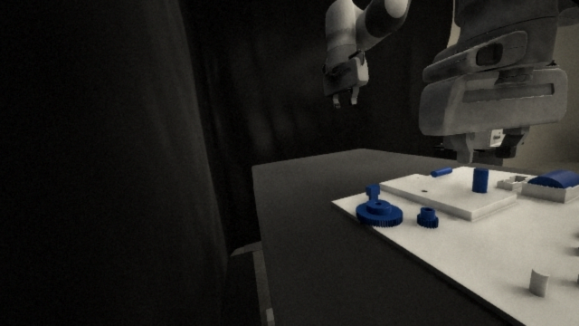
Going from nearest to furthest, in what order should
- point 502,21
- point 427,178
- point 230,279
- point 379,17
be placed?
point 502,21
point 427,178
point 379,17
point 230,279

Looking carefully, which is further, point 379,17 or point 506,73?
point 379,17

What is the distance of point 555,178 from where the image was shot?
0.253 metres

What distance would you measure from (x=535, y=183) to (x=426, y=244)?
235 millimetres

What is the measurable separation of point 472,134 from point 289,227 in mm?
292

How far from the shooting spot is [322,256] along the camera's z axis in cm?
20.9

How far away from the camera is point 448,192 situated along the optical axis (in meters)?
0.290

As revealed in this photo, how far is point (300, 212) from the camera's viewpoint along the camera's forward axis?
1.065 ft

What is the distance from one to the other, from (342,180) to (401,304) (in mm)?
339

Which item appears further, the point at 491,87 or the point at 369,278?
the point at 491,87

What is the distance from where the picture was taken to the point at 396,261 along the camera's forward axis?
0.190m

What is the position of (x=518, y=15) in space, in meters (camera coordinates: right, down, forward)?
(0.259, -0.166, 0.203)

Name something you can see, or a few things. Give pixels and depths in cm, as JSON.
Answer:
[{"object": "blue peg", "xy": [482, 175], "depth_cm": 27.0}, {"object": "large blue toothed disc", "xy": [391, 215], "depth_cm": 24.8}, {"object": "small blue gear", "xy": [430, 220], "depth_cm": 22.6}]

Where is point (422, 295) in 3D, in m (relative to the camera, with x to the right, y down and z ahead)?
(0.112, 0.112, 0.151)

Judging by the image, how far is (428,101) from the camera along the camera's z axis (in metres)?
0.249

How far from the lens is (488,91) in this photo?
0.235 meters

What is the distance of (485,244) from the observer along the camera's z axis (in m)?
0.190

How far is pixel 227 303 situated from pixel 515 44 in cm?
136.7
